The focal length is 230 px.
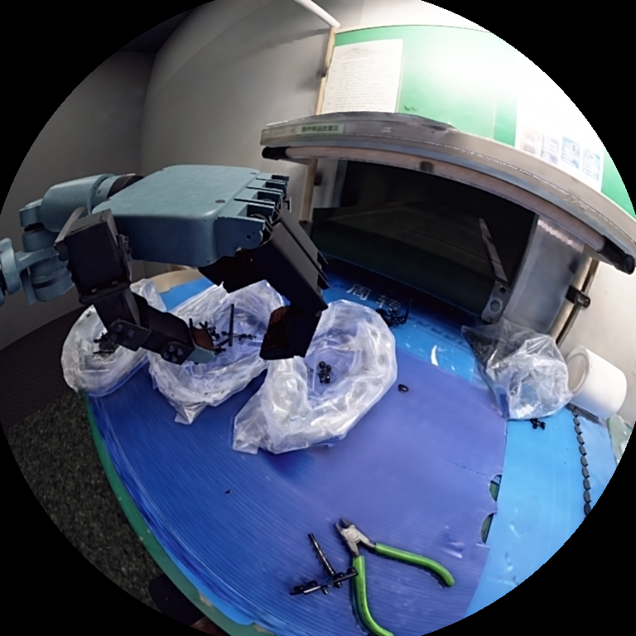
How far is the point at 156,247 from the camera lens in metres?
0.093

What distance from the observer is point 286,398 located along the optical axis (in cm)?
19.5

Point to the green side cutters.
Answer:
(353,535)

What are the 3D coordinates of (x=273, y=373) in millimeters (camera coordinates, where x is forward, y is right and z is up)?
(212, -42, -52)

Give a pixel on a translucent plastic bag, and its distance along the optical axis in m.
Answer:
(320,415), 0.184 m

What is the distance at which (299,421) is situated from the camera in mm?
168

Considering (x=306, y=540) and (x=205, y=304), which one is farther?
(x=205, y=304)

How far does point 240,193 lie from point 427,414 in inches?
11.12

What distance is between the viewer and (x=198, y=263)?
0.103 meters

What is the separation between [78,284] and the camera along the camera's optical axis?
66mm

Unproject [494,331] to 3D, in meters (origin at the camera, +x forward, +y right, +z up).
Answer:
(0.361, 0.349, -0.027)

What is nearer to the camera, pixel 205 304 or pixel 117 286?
pixel 117 286

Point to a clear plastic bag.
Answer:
(500, 351)

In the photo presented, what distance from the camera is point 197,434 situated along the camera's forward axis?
179 millimetres

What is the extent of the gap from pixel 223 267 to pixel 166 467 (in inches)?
7.27

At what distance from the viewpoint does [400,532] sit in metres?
0.121

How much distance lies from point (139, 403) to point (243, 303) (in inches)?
8.30

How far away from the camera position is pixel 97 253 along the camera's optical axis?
0.066 metres

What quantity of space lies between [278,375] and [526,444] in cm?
34.4

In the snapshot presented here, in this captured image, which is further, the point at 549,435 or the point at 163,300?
the point at 163,300
